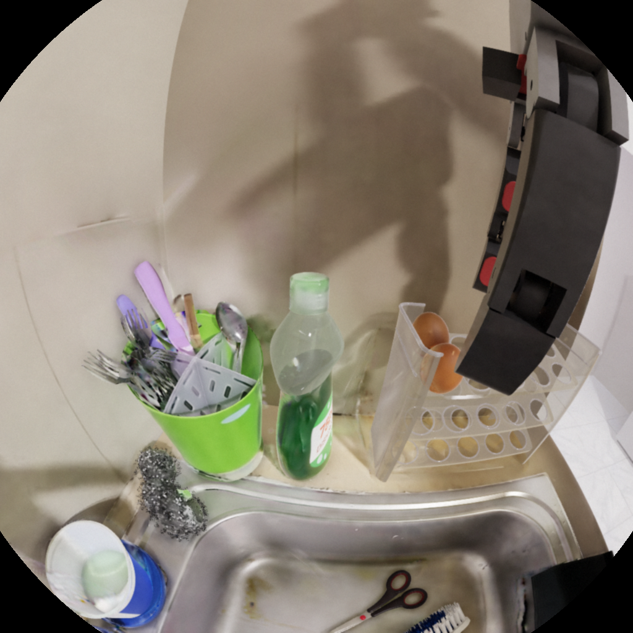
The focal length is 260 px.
Question: Is the cup near column 114, row 536 set back farther from the camera than the clear egg tray near column 559, row 382? Yes or no?
Answer: No

Question: distance camera the scissors near column 393, row 591
(Unit: inches) Roughly is fine. Answer in a sentence.
Answer: The depth is 9 inches.

Question: How far apart are the green dish soap bottle near column 309, row 353 and the cup near column 114, row 536 in real space, point to point (inches)? Roughly is fine. Tell me briefly.
Answer: About 10 inches, straight-line.

Question: What distance is there between the green utensil holder near column 225, row 442 and the steel wool scrubber near column 185, row 512 (inches)? Roughly is fine. Tell me briefly.
Answer: 4 inches

